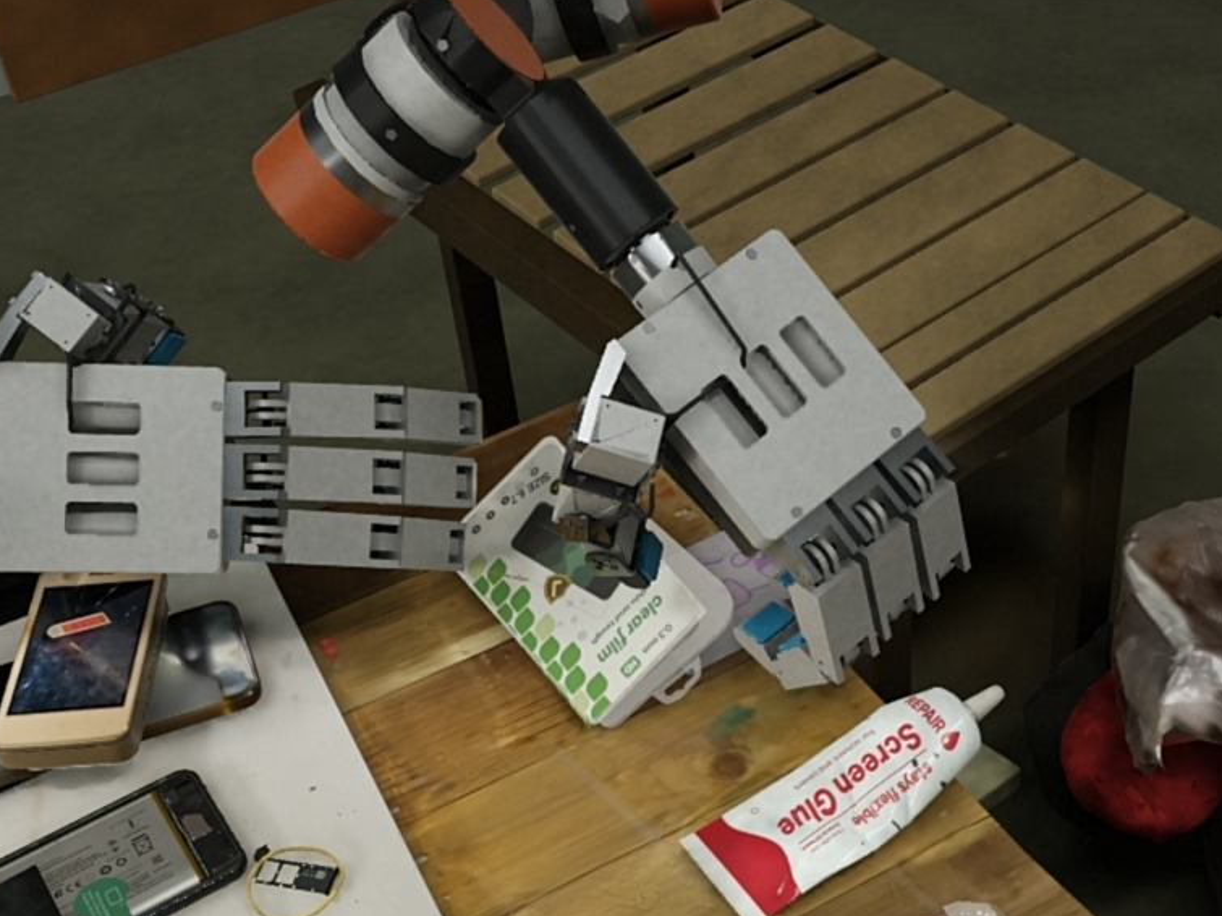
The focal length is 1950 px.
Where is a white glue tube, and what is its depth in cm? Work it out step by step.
Pixel: (866, 771)
Opposite edges: (715, 886), (974, 715)
Apparent size = √((974 - 715)² + (886 - 715)²) = 310 px
Real size ≈ 15.0 cm
Depth = focal length × real size / apparent size = 1950 × 15.0 / 310 = 94.4 cm
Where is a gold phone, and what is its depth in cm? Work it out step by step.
Pixel: (50, 709)
Opposite edges: (16, 656), (147, 682)
Apparent size = √((147 - 16)² + (682 - 656)²) = 134 px
Real size ≈ 7.0 cm
Depth = focal length × real size / apparent size = 1950 × 7.0 / 134 = 101.9 cm
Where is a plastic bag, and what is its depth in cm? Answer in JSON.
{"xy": [1217, 573], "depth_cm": 160.3}
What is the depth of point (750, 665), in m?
1.028
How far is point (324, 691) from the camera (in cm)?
101.9
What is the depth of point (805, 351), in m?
0.896
